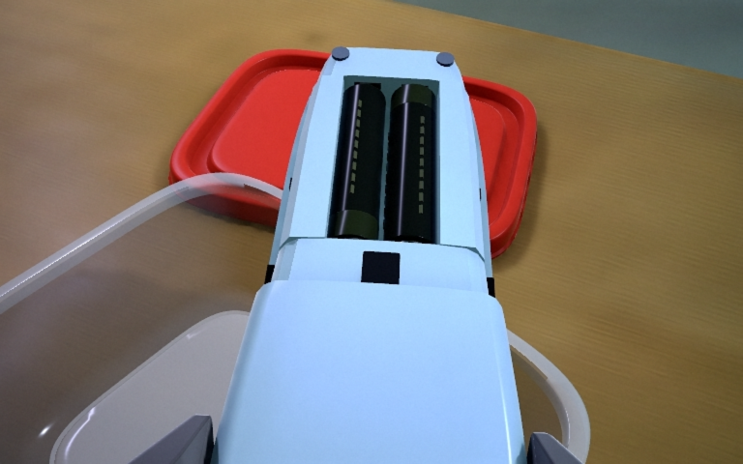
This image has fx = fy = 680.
Operator: The black battery @ (359, 154) — how much sideways and how much up or down to line up? Don't use digits.
Robot: Three millimetres to the left, thirty-eight millimetres up.
Operator: Looking down the gripper's axis, how far ahead of the tips is the black battery @ (359, 154)? Don't use digits.
Robot: Forty-five millimetres.
